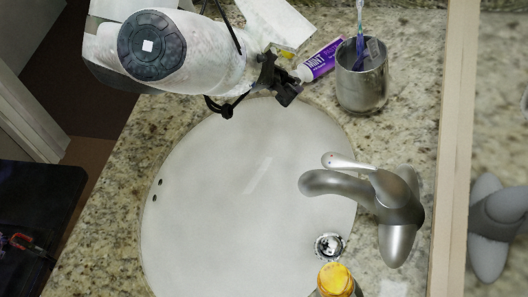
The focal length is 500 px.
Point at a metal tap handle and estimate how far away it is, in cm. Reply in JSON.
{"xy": [328, 163], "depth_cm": 64.2}
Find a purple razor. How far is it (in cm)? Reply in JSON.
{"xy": [368, 51], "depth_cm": 75.9}
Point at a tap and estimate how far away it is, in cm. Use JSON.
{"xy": [389, 207], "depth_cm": 66.2}
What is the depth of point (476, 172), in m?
0.382
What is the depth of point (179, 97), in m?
0.931
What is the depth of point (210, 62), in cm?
50.9
